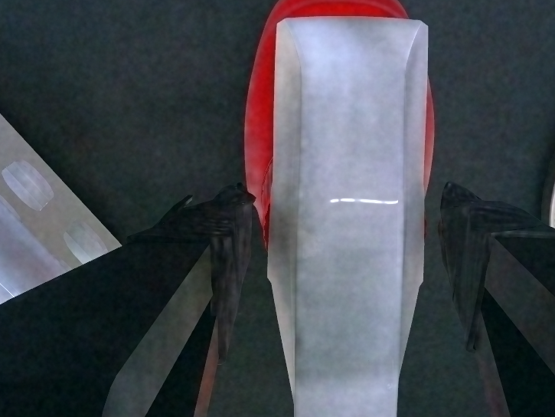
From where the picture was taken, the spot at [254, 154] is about 17.6 cm away.
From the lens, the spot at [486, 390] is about 12.6 cm away.
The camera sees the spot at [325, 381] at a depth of 11.9 cm.
